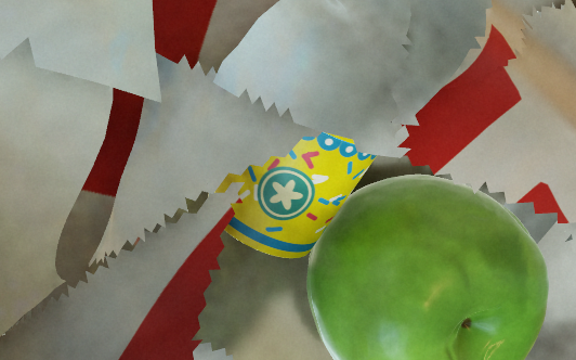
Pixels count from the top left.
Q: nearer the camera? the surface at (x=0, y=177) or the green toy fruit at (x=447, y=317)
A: The surface at (x=0, y=177)
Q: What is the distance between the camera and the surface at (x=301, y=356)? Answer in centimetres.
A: 28.9 centimetres
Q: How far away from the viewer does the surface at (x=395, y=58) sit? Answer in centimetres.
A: 14.3 centimetres
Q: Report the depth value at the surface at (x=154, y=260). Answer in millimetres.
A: 183 millimetres
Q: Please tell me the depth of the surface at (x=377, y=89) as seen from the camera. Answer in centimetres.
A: 14.9 centimetres
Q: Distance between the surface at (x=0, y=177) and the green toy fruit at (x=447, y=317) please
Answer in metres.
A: 0.144 metres
